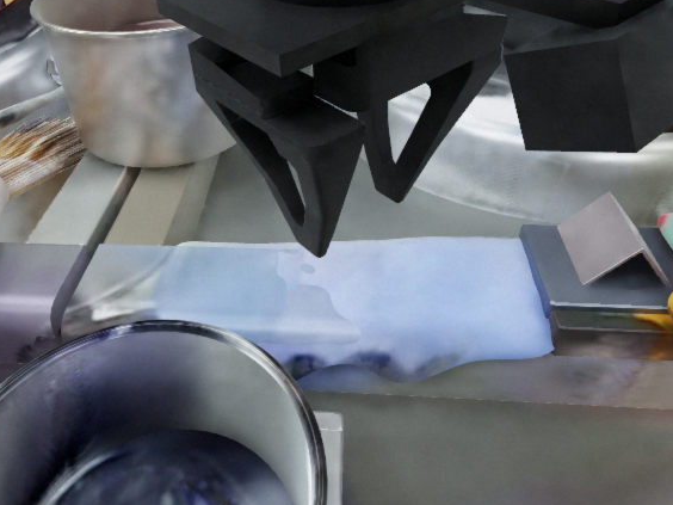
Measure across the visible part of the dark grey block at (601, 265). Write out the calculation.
Physical size ≈ 10.0 cm
Opposite edges: (586, 206), (627, 359)
Apparent size = √((627 − 586)² + (359 − 206)²) = 158 px
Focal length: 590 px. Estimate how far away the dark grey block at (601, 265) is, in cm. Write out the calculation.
Depth = focal length × physical size ÷ apparent size = 590 × 10.0 ÷ 158 = 37.3 cm
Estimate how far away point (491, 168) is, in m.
0.533
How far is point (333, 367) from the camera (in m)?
0.381
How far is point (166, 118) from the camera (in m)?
0.495
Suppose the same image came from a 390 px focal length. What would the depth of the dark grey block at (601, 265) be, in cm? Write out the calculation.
Depth = focal length × physical size ÷ apparent size = 390 × 10.0 ÷ 158 = 24.7 cm
